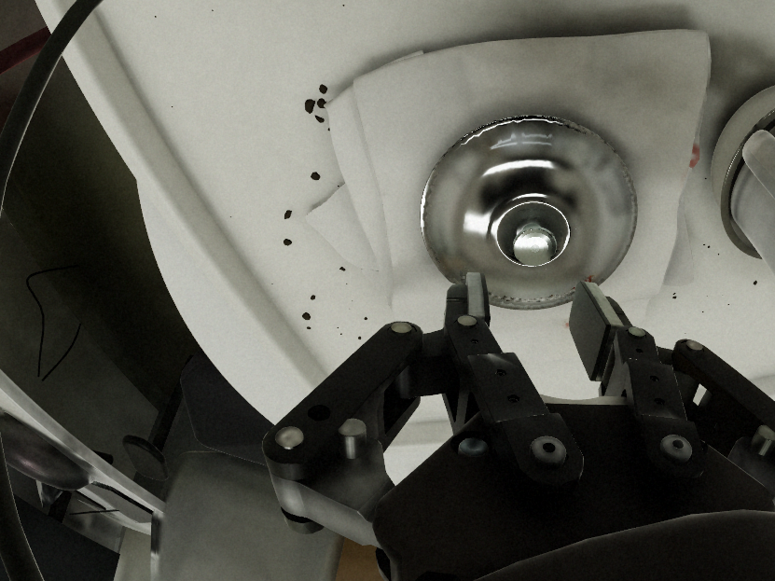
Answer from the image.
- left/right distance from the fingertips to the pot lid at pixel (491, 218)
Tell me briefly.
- Close to 1.4 centimetres left.
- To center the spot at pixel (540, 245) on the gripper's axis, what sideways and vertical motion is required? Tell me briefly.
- Roughly 0.5 centimetres right and 1.9 centimetres up.
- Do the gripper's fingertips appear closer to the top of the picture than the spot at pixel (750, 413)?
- Yes.
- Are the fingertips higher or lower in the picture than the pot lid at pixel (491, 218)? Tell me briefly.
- The fingertips are lower in the picture.
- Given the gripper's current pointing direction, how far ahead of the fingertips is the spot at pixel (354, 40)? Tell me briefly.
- About 3.6 centimetres along the axis.
